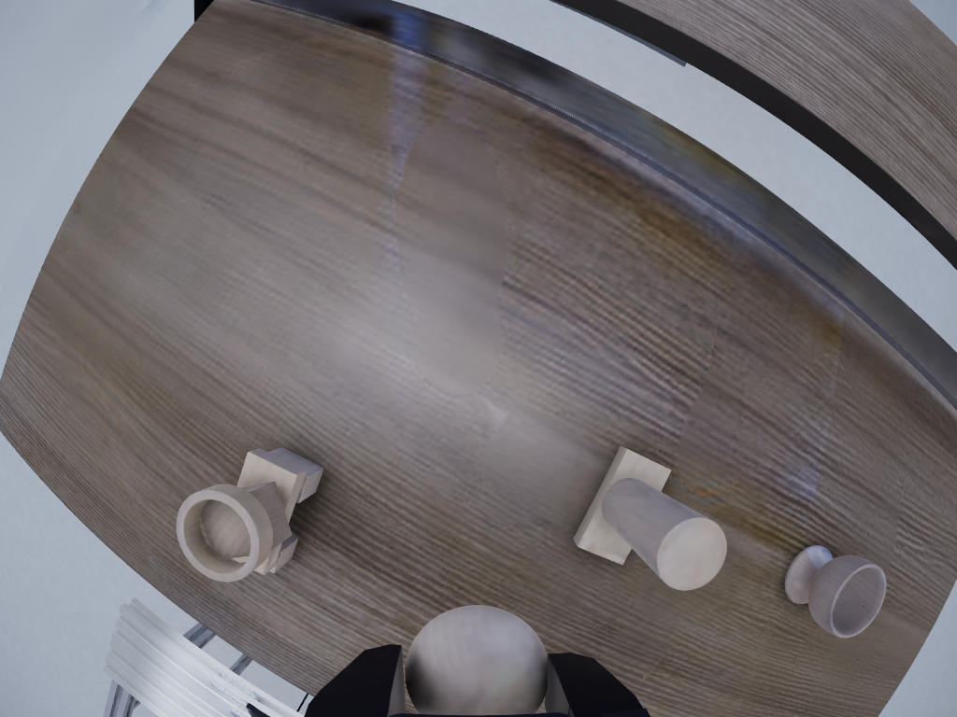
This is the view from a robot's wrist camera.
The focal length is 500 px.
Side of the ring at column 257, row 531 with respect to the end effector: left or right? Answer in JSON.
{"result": "left"}
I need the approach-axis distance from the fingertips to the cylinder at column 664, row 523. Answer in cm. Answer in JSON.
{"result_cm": 5.1}
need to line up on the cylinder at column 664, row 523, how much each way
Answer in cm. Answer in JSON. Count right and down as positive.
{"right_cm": 7.2, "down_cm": -3.2}
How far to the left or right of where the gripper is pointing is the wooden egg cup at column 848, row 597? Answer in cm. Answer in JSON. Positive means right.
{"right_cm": 23.7}
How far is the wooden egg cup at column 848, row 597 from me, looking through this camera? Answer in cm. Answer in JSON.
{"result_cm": 23.0}
